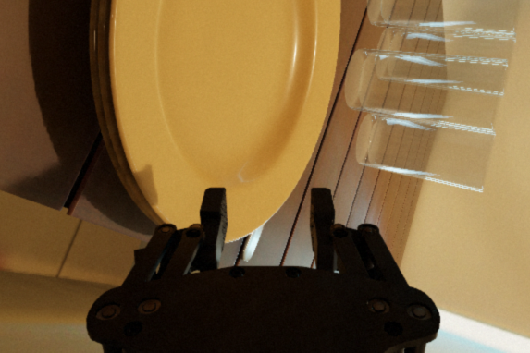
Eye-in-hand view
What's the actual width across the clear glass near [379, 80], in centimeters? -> ~6.8 cm
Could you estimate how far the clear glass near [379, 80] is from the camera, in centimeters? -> ~46.8 cm
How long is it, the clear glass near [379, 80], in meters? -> ~0.150 m
